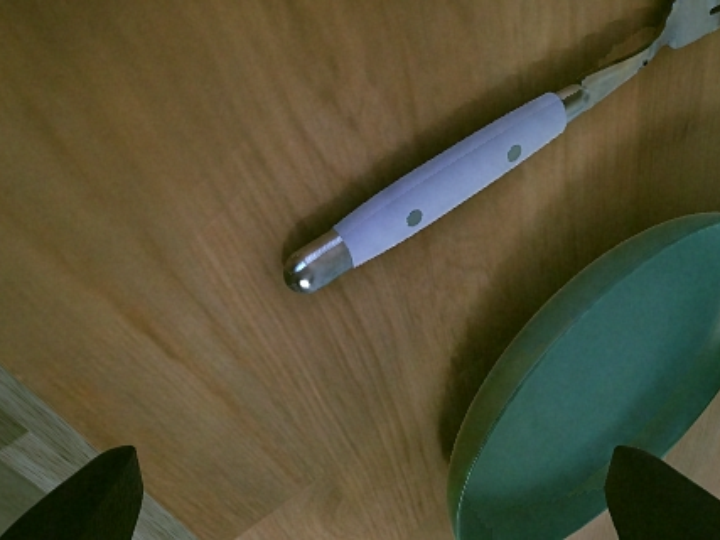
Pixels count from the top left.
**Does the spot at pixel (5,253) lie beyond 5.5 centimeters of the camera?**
Yes.

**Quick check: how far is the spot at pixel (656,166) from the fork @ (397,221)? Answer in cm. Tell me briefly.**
Close to 13.1 centimeters.

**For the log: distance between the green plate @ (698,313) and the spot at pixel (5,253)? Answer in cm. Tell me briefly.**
They're about 31.0 centimeters apart.

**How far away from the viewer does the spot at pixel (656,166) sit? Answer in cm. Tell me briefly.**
Roughly 24.6 centimeters.

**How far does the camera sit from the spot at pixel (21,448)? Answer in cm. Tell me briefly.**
127.8 centimeters, roughly.

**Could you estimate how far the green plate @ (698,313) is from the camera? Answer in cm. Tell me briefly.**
It's about 32.4 centimeters away.

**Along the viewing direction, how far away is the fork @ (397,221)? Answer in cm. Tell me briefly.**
I'd say 16.9 centimeters.

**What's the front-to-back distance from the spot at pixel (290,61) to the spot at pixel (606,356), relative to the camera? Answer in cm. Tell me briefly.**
That's about 16.2 centimeters.

